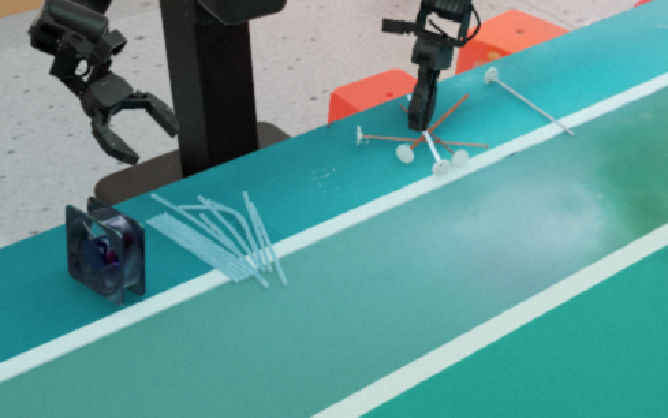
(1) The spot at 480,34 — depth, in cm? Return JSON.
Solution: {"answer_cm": 350}
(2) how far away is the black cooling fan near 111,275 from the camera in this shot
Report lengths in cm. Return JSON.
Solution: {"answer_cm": 207}
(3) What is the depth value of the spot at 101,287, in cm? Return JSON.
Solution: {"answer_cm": 209}
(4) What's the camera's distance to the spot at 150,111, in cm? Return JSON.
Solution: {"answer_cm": 221}
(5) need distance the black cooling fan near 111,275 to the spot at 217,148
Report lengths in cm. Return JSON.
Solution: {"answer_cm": 92}
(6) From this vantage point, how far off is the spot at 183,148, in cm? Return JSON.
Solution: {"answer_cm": 306}
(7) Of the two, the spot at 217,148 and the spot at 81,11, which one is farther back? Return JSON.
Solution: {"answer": "spot at 217,148"}
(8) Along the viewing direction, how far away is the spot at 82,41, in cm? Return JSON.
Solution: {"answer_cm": 216}
